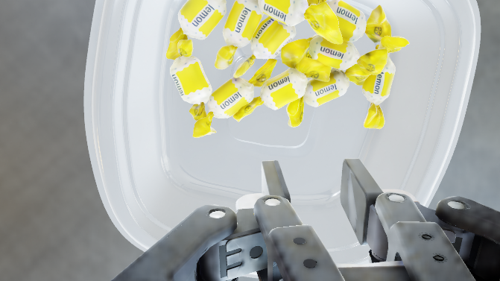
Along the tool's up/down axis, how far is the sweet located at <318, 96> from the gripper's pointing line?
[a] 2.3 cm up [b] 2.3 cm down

[a] 2.3 cm up

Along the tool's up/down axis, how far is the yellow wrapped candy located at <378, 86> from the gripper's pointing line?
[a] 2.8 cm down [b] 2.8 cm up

[b] 2.8 cm up

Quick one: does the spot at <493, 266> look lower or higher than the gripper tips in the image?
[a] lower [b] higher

[a] lower

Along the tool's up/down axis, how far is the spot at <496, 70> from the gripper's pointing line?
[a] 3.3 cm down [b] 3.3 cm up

[b] 3.3 cm up

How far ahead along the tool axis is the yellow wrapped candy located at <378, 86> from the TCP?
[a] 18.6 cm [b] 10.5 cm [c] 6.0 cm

[c] 6.0 cm

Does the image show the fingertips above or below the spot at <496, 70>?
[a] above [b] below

[b] below

